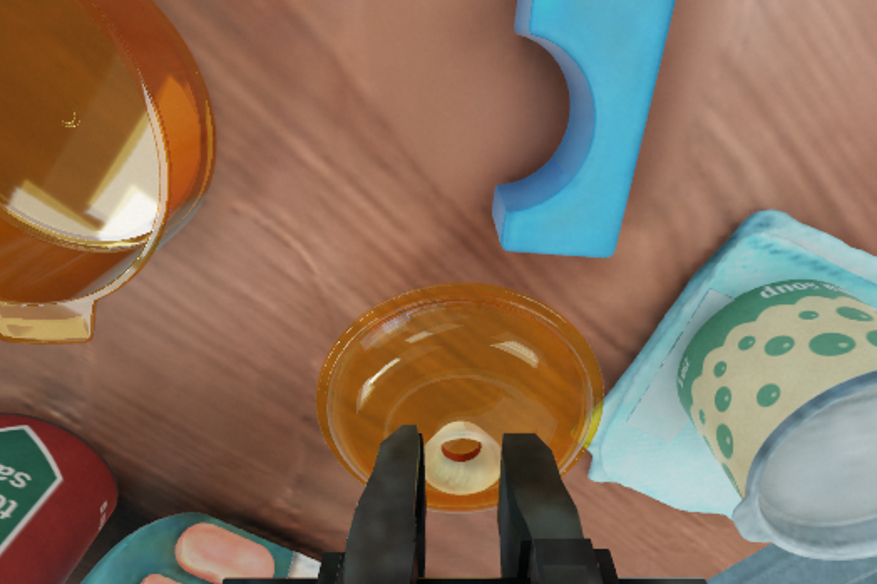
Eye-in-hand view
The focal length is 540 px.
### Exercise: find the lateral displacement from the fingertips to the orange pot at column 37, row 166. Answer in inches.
Left 4.9 in

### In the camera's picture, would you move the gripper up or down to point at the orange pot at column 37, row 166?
Up

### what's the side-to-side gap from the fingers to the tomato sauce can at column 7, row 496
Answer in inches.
Left 5.9 in

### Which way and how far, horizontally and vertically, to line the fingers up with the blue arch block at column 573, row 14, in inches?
Right 0.9 in, up 4.2 in

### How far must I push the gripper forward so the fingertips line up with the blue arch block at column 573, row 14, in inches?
1.0 in

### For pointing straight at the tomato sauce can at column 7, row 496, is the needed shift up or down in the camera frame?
Down

